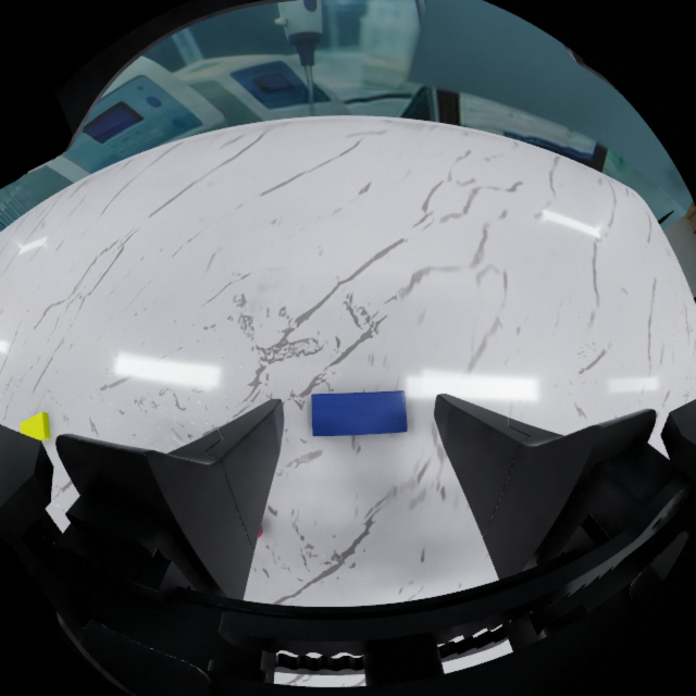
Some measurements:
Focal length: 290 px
Pixel <486, 439> and the blue domino at pixel <325, 410>: which of them is farther from the lens?
blue domino at pixel <325, 410>
Pixel <567, 131> and pixel <440, 373>: which of them is farther from the lens?
pixel <567, 131>
Pixel <87, 345> and pixel <499, 182>: which of them is farther from the lens?
pixel <499, 182>
Pixel <323, 600> and pixel <291, 261>: which of them is farther from the lens?
pixel <291, 261>
